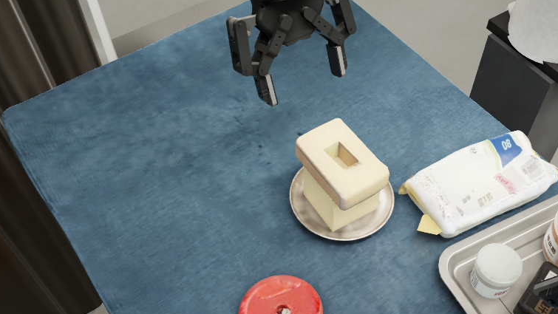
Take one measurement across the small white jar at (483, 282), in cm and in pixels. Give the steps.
Actual size: about 4.5 cm
Edges: (470, 275), (505, 294)
Apparent size = sqrt((505 - 470)^2 + (294 - 275)^2) = 40 px
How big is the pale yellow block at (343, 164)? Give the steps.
Actual size: about 11.1 cm
Edges: (313, 129), (371, 196)
Apparent size = sqrt((371 - 313)^2 + (196 - 129)^2) = 89 px
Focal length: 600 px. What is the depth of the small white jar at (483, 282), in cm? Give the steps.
Depth = focal length * actual size / apparent size = 600 * 4.5 / 40 = 67.5 cm
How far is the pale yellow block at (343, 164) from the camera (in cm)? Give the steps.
Depth = focal length * actual size / apparent size = 600 * 11.1 / 89 = 74.8 cm
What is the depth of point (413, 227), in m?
0.78
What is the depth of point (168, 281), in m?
0.73
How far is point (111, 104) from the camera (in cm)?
89.9
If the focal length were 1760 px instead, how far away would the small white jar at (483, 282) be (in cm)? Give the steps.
Depth = focal length * actual size / apparent size = 1760 * 4.5 / 40 = 198.0 cm
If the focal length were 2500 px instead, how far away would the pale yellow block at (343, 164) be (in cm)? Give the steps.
Depth = focal length * actual size / apparent size = 2500 * 11.1 / 89 = 311.8 cm
